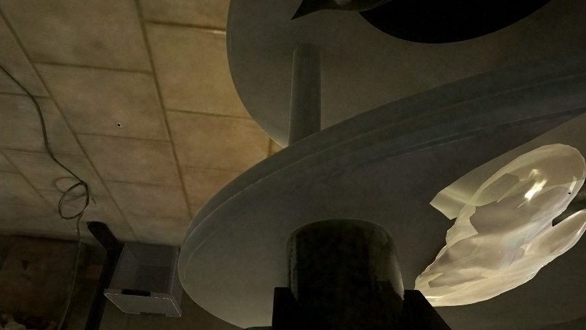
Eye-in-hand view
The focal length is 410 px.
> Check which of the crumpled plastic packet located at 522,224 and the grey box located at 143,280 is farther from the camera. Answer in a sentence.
Given the crumpled plastic packet located at 522,224 and the grey box located at 143,280, the farther one from the lens is the grey box.
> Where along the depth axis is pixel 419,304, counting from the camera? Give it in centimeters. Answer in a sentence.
Pixel 419,304 has a depth from the camera of 14.3 centimeters.
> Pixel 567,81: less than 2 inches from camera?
no
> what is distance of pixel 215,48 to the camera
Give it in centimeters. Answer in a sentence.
Looking through the camera, pixel 215,48 is about 91.1 centimeters away.
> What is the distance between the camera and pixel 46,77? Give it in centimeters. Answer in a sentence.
The range from the camera to pixel 46,77 is 101.5 centimeters.
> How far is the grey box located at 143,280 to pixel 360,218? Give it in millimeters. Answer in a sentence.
The Euclidean distance from the grey box located at 143,280 to pixel 360,218 measures 1980 millimeters.
